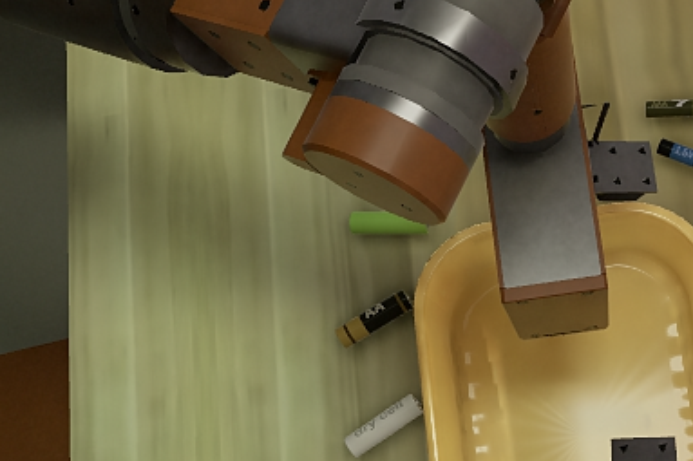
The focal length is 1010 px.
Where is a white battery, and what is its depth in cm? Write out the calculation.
Location: (375, 432)
Endpoints: (349, 448), (419, 401)
Apparent span = √((419 − 349)² + (448 − 401)²) = 84 px
Real span ≈ 5.1 cm
Depth = focal length × real span ÷ apparent span = 1010 × 5.1 ÷ 84 = 61.3 cm
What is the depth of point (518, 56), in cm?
28.4
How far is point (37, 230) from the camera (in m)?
1.52
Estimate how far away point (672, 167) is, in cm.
63.8
